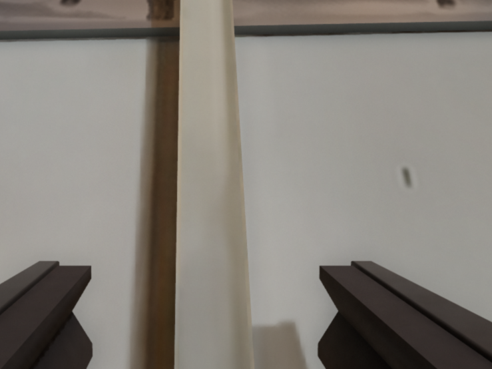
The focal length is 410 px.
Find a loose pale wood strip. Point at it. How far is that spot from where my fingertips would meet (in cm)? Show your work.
Where the fingertips would meet: pixel (204, 305), depth ≈ 9.7 cm
Loose pale wood strip: pixel (204, 18), depth ≈ 11.3 cm
Forward = object depth - fingertip depth = 11.3 - 9.7 = 1.6 cm
Right of the fingertips ≈ 0.0 cm
Down from the fingertips ≈ -7.4 cm
Distance = √(forward² + right² + down²) = √(1.6² + 0.0² + (-7.4)²) = 7.6 cm
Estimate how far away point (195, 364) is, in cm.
7.5
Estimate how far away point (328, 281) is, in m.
0.09
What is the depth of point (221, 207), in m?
0.09
